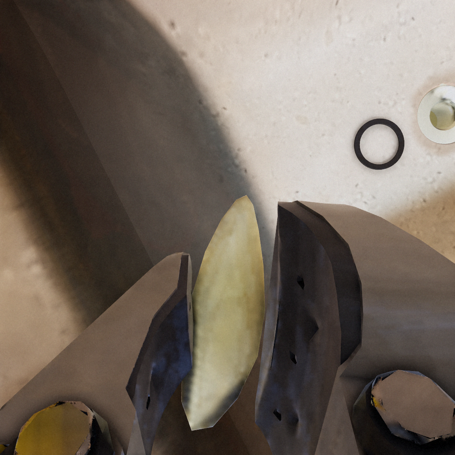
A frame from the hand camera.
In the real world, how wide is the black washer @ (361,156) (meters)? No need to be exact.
Roughly 0.05 meters
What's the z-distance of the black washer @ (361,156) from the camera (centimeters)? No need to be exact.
Roughly 36 centimeters
